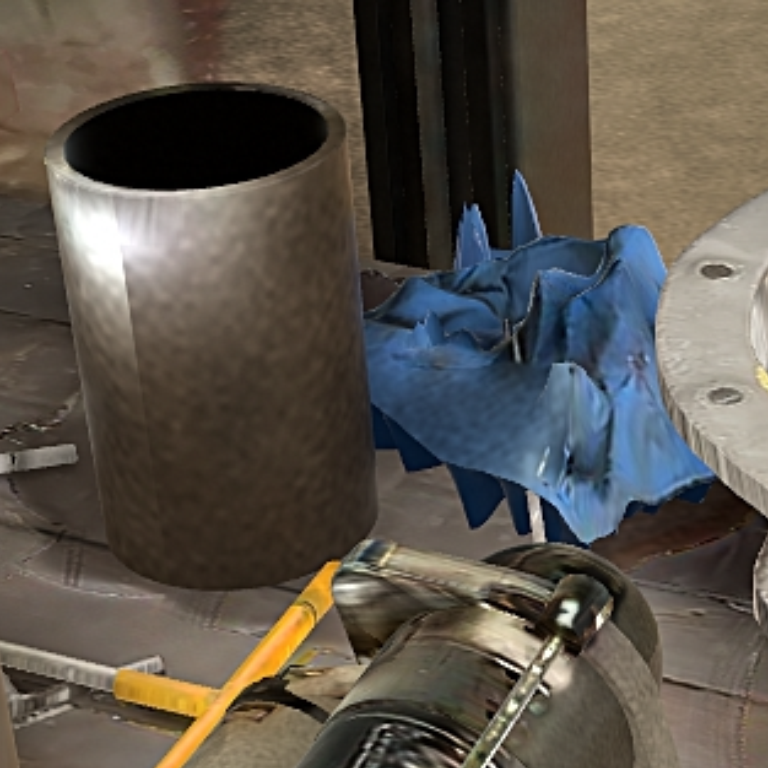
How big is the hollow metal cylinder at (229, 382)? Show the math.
Actual size ≈ 16.9 cm
Edges: (187, 83), (259, 588)
Apparent size = sqrt((259 - 187)^2 + (588 - 83)^2) = 510 px
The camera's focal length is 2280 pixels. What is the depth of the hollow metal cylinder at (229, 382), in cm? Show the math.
Depth = focal length * actual size / apparent size = 2280 * 16.9 / 510 = 75.6 cm
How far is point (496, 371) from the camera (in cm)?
77.1
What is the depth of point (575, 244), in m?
0.825
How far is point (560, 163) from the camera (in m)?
1.340
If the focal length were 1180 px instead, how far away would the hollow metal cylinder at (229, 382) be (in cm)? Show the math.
Depth = focal length * actual size / apparent size = 1180 * 16.9 / 510 = 39.1 cm
